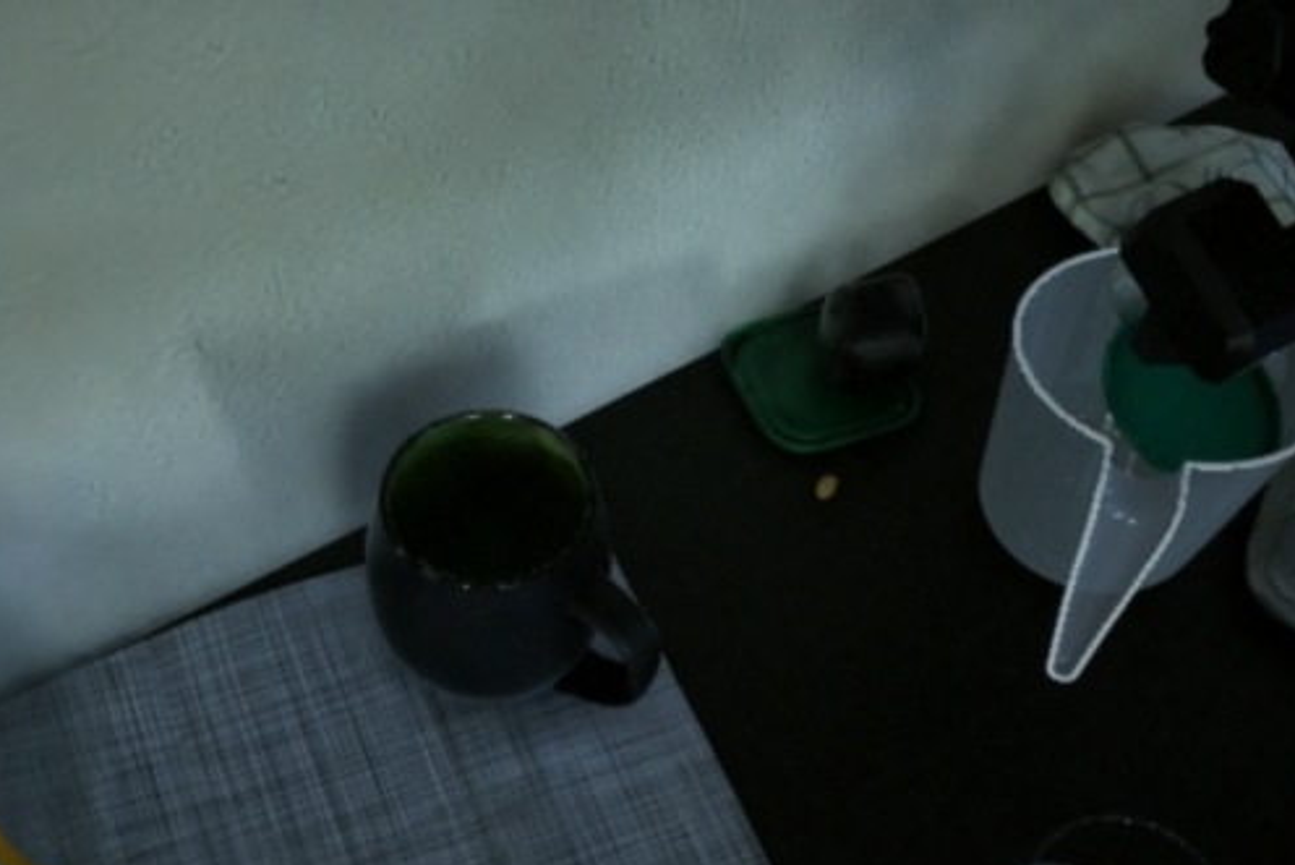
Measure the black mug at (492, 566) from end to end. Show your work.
Real span ≈ 11.9 cm
Edge pixels: (434, 421), (541, 689)
Span in the image = sqrt((541 - 434)^2 + (689 - 421)^2) = 289 px
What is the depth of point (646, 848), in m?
0.591
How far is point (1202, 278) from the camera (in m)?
0.460
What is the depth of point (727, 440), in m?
0.717
